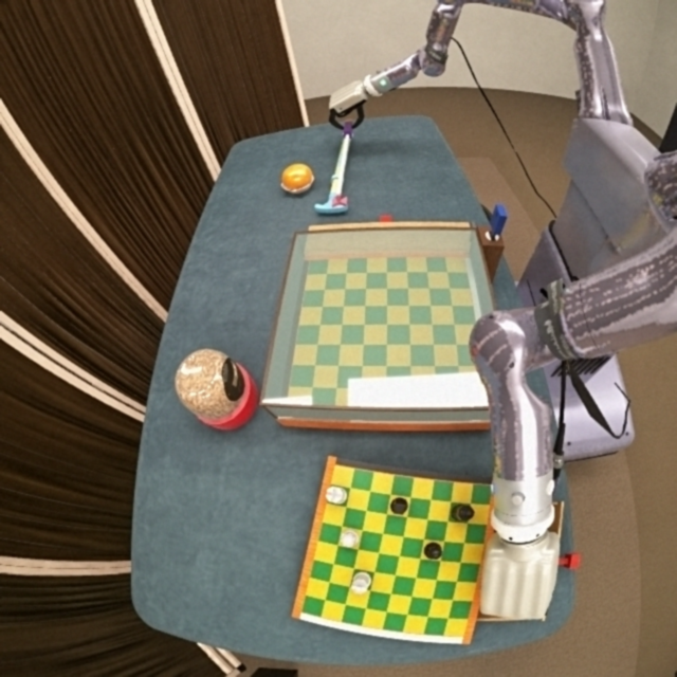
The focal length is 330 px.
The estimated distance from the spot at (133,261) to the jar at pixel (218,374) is 1.02 meters.
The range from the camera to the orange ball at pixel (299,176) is 0.73 meters.
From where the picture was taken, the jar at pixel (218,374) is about 0.42 meters away.
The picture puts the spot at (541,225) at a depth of 1.55 meters.
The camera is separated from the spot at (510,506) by 0.23 meters.
